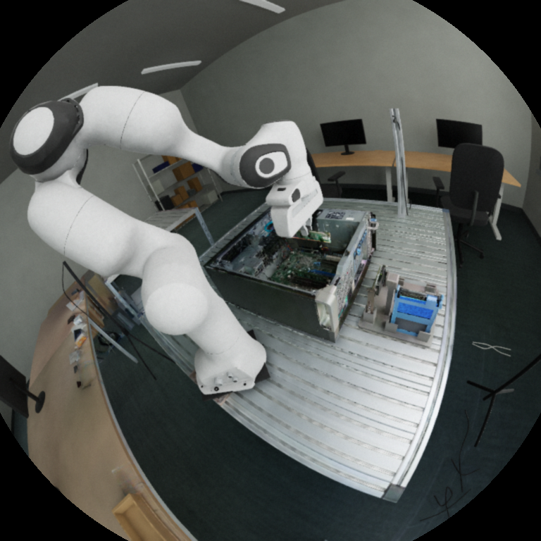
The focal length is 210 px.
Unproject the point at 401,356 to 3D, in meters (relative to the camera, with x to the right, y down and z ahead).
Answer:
(0.339, 0.222, 0.438)

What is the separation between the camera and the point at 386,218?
0.885 m

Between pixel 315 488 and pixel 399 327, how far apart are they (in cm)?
105.3

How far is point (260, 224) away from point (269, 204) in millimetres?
404

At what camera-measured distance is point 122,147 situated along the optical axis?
243mm

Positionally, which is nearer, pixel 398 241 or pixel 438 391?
pixel 438 391

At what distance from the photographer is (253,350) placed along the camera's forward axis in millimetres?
501

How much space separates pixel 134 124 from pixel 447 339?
819 mm

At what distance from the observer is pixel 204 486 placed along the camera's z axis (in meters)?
0.776

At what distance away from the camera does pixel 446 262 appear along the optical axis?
576 mm

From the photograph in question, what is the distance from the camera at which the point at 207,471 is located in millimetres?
863

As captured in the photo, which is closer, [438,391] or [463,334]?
[438,391]

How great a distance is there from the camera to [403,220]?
835 mm

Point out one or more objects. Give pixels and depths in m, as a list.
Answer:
- hard drive [414, 313]: 0.401 m
- gpu [377, 284]: 0.532 m

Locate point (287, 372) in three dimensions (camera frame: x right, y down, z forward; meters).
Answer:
(0.046, 0.273, 0.520)

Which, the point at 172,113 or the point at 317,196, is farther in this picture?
the point at 317,196

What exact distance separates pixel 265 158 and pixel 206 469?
1626 mm

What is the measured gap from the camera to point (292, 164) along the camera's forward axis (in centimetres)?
40.1
